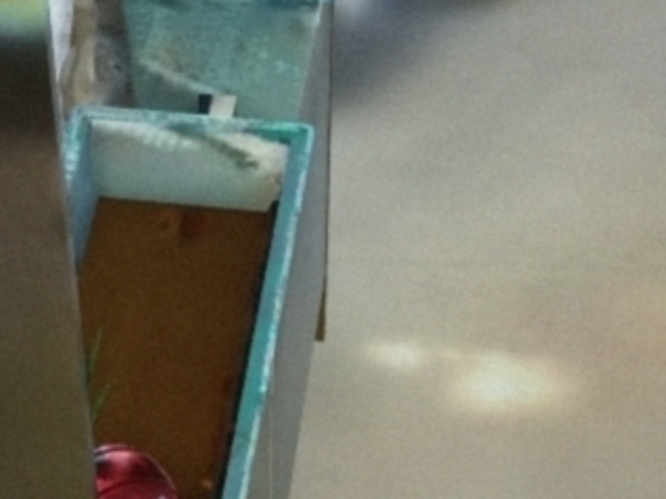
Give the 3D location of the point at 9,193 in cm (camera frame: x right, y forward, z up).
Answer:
(-10.5, 121.4, 1.8)

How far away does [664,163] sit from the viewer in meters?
2.739

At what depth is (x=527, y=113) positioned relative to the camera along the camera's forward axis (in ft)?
9.131

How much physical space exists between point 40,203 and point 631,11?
1.708 m

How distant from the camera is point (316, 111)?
2341 millimetres

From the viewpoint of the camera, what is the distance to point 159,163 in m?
1.559

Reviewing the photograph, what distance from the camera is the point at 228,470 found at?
138.8cm

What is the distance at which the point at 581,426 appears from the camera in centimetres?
251.7

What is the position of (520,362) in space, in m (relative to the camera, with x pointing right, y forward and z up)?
(0.127, 2.567, -0.077)

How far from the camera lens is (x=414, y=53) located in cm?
283.9

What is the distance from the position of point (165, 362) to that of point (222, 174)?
106 millimetres

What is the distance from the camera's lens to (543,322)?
8.529 feet

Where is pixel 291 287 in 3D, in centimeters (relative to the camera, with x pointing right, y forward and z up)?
(-2.5, 225.1, -2.2)

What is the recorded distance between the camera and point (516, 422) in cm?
251.9
